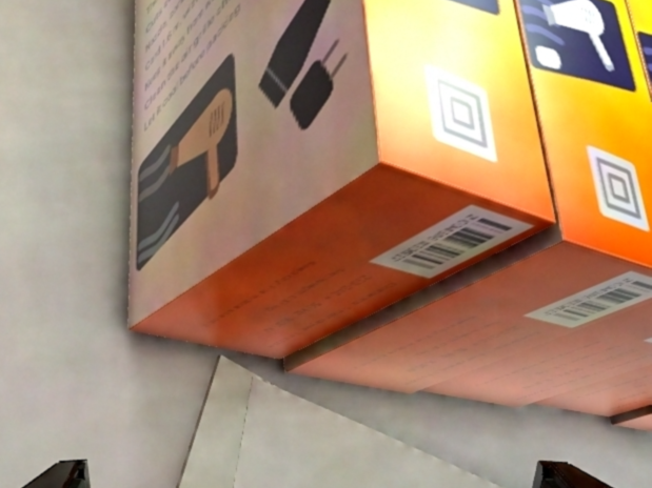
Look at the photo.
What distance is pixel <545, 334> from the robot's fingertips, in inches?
7.3
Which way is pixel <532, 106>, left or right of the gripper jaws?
right
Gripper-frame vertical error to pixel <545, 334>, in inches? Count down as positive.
3.3
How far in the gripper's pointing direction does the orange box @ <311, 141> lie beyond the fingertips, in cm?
11.4
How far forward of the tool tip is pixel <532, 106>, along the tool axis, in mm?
136
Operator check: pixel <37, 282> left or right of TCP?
left
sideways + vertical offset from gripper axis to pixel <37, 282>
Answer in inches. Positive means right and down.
(-2.6, 2.5)
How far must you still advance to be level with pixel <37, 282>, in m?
0.140
